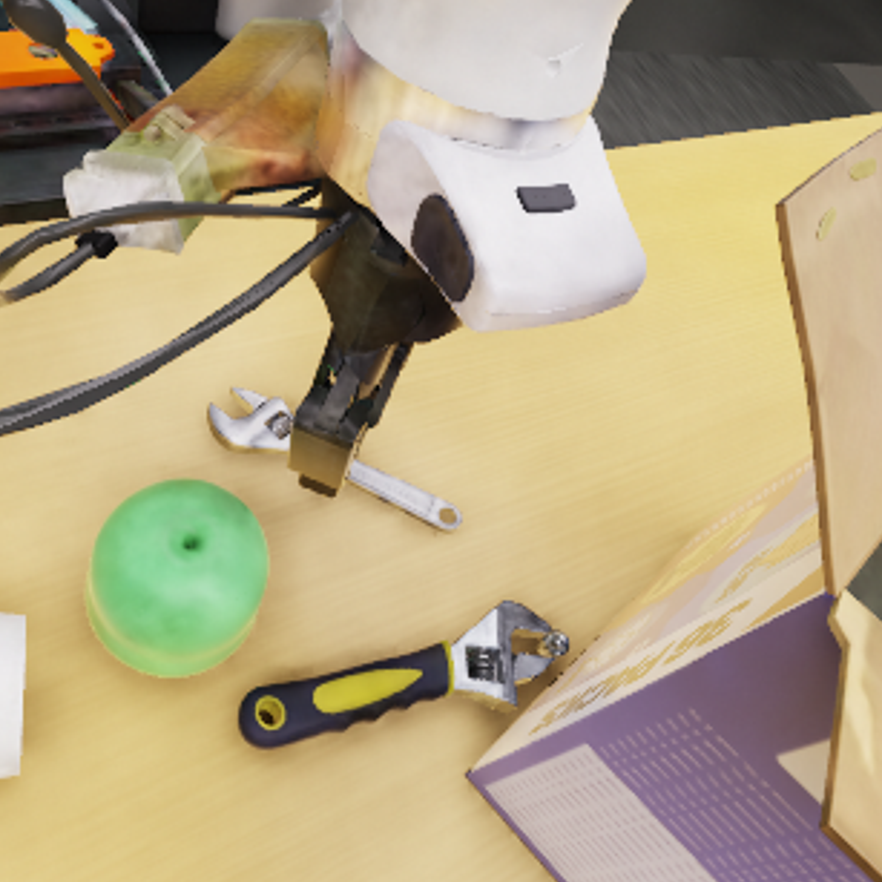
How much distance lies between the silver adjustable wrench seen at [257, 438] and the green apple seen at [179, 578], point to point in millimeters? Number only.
128
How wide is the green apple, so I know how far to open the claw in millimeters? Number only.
73
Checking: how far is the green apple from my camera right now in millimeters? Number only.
316
